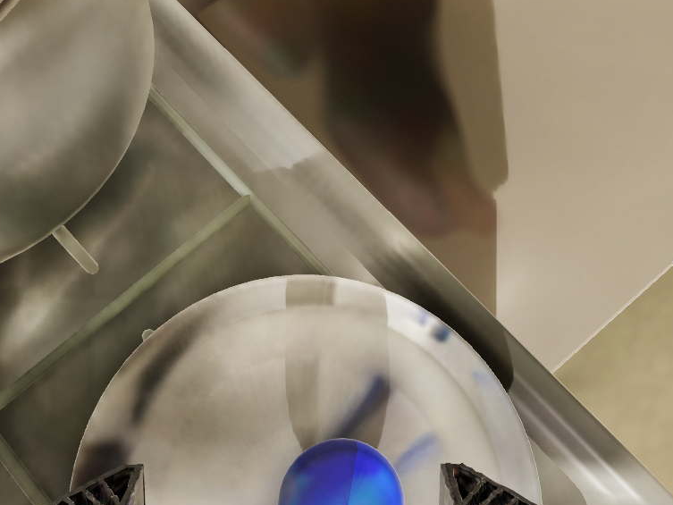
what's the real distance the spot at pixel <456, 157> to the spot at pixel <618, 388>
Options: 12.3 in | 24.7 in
24.7 in
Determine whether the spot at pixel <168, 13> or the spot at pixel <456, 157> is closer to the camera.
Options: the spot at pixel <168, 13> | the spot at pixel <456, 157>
the spot at pixel <168, 13>
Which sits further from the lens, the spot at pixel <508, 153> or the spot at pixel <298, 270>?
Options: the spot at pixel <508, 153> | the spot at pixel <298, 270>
the spot at pixel <508, 153>
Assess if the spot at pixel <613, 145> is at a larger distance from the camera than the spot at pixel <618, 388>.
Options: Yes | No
No
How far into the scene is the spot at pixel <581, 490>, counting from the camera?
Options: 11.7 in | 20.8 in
11.7 in
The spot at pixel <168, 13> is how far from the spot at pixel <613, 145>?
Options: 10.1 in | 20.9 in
20.9 in
